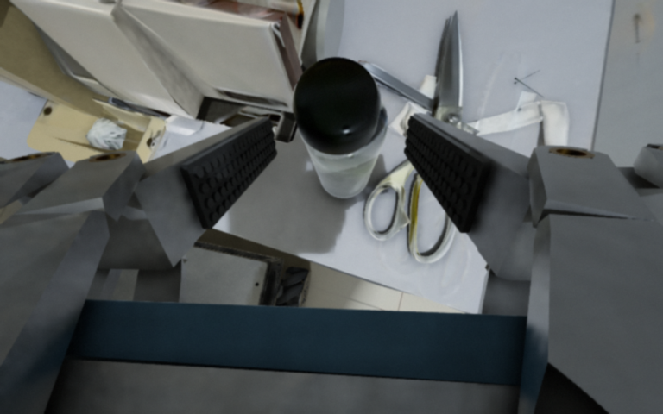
Okay, the metal tweezers at (414,97) versus pixel (232,150): which one's closer to the camera?
A. pixel (232,150)
B. the metal tweezers at (414,97)
Answer: A
Tell me the distance from the viewpoint to pixel (387,352).
Answer: 17 mm
How do the small bottle at (335,179) and the scissors at (448,69) compare, which is closer to the camera?
A. the scissors
B. the small bottle
Answer: B
Using depth, how far is pixel (110,177) from pixel (387,352)?
A. 47 mm
B. 88 mm
C. 165 mm
Answer: A
Could you estimate how far pixel (36,280) is from the camera?
Answer: 18 mm
Depth order question: does the narrow white strip at (555,135) come after pixel (448,188) going away from the camera?
A. No
B. Yes
Answer: B
